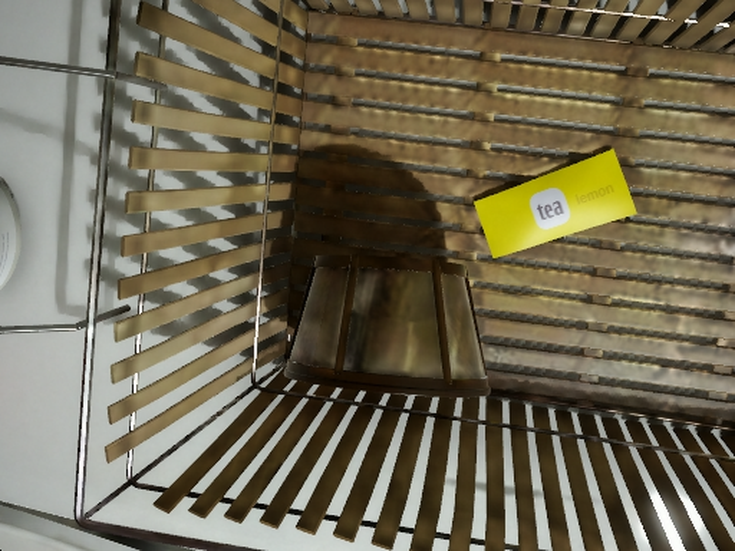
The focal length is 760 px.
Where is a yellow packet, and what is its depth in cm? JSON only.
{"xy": [508, 213], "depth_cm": 33.9}
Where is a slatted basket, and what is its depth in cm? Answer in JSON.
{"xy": [470, 187], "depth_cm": 34.3}
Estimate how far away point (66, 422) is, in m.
0.393
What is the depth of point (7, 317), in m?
0.385
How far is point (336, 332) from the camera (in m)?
0.292
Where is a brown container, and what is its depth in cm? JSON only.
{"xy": [391, 297], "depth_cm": 28.9}
